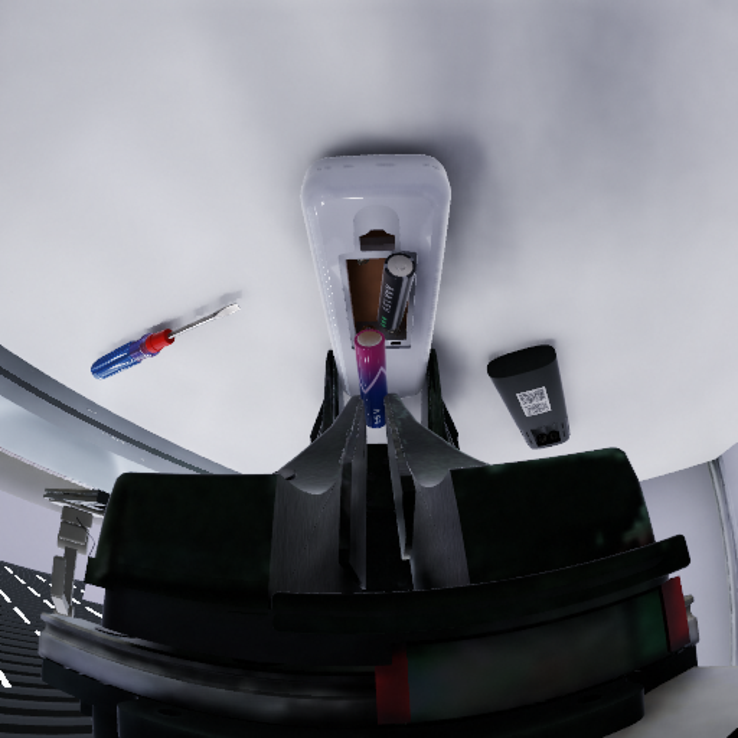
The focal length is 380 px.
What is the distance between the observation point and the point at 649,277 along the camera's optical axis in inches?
5.73

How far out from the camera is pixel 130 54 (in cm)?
6.8

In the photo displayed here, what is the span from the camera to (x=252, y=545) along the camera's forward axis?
30 mm

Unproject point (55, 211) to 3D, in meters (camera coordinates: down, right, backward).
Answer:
(-0.066, -0.130, -0.111)

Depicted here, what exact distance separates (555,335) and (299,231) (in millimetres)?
142

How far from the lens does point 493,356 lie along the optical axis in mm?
207

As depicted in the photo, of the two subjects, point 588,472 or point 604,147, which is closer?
point 588,472

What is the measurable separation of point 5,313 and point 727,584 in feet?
3.493

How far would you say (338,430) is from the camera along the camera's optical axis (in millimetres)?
107

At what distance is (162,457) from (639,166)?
482 millimetres

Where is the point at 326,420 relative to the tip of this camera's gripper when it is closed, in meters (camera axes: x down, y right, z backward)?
(0.018, -0.023, -0.047)

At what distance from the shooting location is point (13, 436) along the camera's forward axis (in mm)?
387

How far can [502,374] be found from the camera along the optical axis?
7.84 inches

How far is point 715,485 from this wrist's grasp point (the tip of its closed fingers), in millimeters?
810

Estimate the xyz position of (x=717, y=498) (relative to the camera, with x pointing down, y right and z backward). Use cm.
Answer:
(25.9, 69.9, -50.6)

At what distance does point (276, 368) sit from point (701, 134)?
237mm

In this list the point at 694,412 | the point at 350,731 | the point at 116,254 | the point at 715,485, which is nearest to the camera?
the point at 350,731

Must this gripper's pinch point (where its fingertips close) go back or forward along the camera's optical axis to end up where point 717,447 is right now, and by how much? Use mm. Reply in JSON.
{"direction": "forward", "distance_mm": 290}

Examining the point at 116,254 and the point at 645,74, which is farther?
the point at 116,254

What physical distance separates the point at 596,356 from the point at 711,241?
10.3cm

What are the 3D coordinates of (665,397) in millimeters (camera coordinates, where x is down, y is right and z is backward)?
(24, 255, -259)

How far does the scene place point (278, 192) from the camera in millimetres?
119

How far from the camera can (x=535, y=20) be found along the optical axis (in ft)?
0.211

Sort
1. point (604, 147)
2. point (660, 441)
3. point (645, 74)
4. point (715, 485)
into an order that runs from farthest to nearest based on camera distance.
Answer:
point (715, 485) > point (660, 441) > point (604, 147) > point (645, 74)

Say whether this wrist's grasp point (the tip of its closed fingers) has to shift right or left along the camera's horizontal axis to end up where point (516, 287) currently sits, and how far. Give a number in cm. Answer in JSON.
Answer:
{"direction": "right", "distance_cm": 6.4}

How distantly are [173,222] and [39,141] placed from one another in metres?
0.067

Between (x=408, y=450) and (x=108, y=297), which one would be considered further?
(x=108, y=297)
